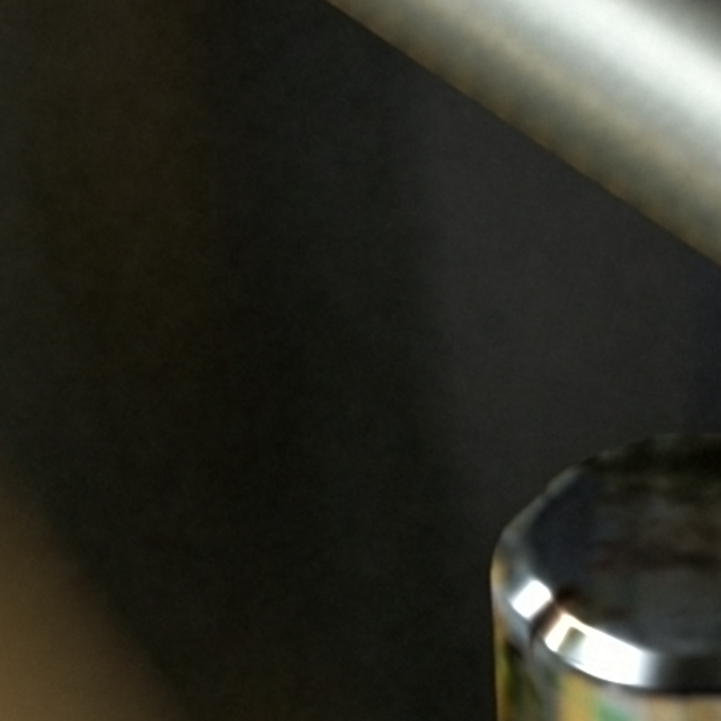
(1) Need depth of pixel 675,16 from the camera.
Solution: The camera sees pixel 675,16 at a depth of 27.4in.
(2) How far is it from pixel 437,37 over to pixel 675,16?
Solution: The Euclidean distance from pixel 437,37 to pixel 675,16 measures 1.8in.
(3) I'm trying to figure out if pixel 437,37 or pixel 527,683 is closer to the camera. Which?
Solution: Looking at pixel 437,37 and pixel 527,683, what sits nearer the lens is pixel 527,683.
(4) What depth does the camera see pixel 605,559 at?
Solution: The depth at pixel 605,559 is 18.1in.
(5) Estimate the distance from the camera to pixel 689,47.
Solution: The z-distance from the camera to pixel 689,47 is 27.2in.
